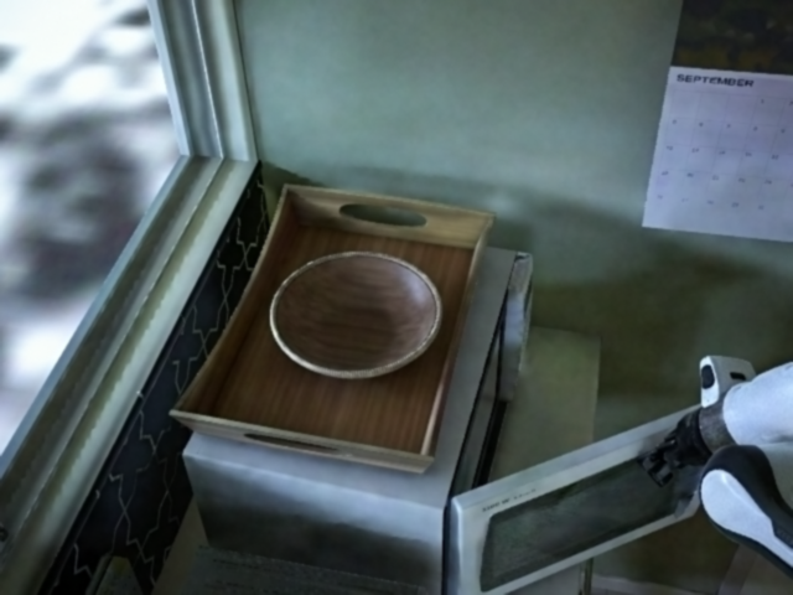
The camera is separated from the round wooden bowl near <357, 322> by 5 ft.
